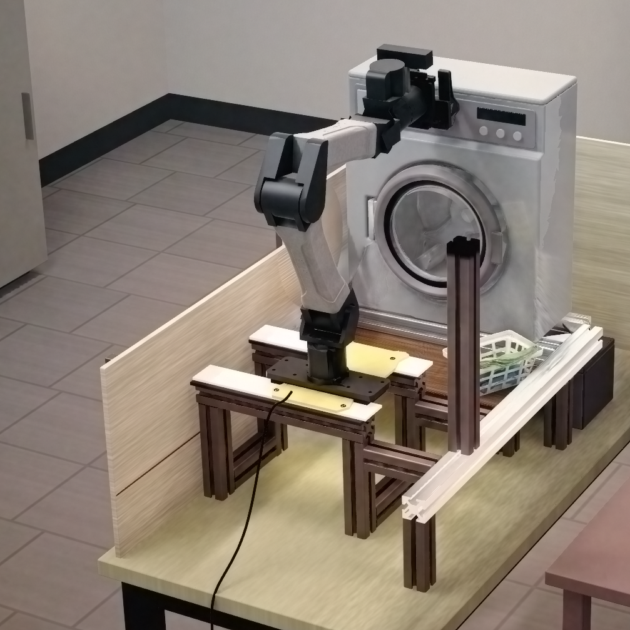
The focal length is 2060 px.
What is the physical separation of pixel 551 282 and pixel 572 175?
190mm

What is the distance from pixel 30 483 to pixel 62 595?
1.750ft

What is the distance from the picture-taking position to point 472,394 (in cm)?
320.6

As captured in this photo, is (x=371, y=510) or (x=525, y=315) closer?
(x=371, y=510)

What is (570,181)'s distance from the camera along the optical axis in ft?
11.796

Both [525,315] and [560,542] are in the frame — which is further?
[560,542]

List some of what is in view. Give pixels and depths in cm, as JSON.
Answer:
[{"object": "white basket", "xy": [487, 340], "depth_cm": 357.4}]

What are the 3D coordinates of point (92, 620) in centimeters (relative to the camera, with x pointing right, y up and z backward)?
(-48.5, -66.6, -449.7)

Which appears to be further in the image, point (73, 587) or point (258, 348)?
point (73, 587)

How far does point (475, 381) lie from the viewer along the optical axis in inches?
126.36

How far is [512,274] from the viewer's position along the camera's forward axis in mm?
3571

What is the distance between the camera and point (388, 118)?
332.0cm

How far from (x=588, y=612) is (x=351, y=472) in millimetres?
437

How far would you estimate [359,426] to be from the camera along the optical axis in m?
3.259

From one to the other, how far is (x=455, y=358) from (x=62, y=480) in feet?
6.881

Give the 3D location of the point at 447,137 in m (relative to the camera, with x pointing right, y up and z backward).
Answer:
(0.228, 0.306, -3.553)

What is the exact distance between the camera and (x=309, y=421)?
3309 millimetres

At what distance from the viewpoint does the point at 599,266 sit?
12.836 feet
